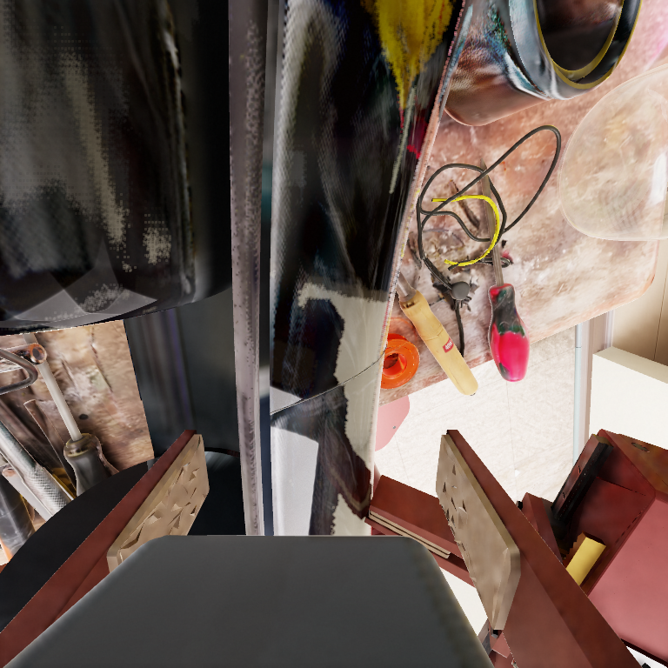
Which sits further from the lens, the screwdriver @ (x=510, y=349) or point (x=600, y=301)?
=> point (x=600, y=301)
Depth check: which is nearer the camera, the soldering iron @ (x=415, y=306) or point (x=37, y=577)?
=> point (x=37, y=577)
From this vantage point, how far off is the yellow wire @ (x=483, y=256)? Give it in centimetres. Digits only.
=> 26.6
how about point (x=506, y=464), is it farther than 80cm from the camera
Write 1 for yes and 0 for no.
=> 1
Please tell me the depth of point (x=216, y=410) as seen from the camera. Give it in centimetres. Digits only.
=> 20.8
